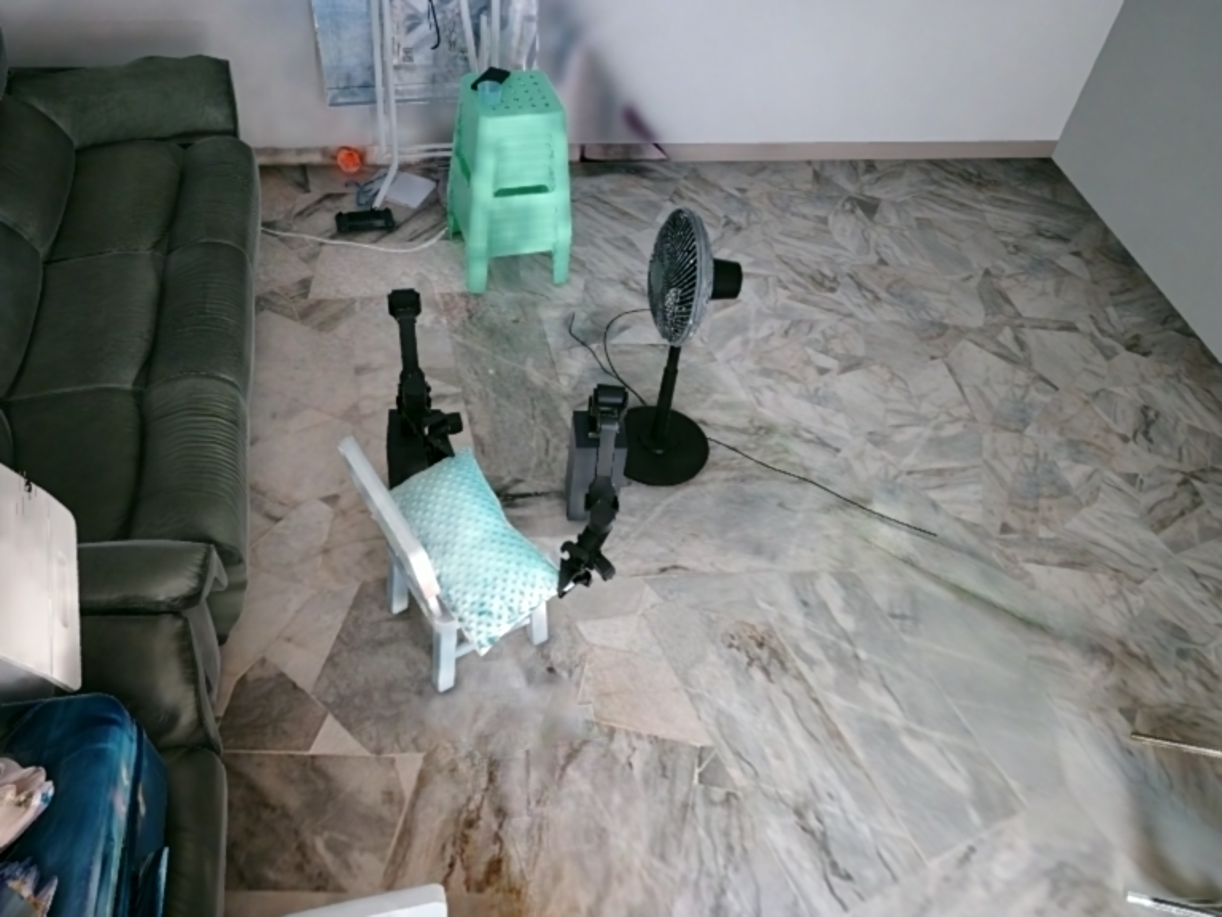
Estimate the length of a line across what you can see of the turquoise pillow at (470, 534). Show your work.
Actual span ~ 42.6 cm
Endpoints: (425, 469), (526, 615)
Span in the image = sqrt((526 - 425)**2 + (615 - 469)**2) = 178 px
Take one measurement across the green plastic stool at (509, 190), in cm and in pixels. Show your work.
Actual span ~ 57.6 cm
Endpoints: (509, 76), (509, 254)
Span in the image = 254 - 76 = 178 px
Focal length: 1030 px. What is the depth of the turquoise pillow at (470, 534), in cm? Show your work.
Distance = focal length * actual span / span in the image = 1030 * 42.6 / 178 = 246.5 cm
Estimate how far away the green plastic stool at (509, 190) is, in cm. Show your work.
Distance = focal length * actual span / span in the image = 1030 * 57.6 / 178 = 333.3 cm
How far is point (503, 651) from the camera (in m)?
2.695
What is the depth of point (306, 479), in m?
3.008
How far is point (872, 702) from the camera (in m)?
2.709
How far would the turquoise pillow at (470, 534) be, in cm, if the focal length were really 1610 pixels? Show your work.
Distance = focal length * actual span / span in the image = 1610 * 42.6 / 178 = 385.3 cm
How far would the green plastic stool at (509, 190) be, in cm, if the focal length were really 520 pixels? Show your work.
Distance = focal length * actual span / span in the image = 520 * 57.6 / 178 = 168.3 cm
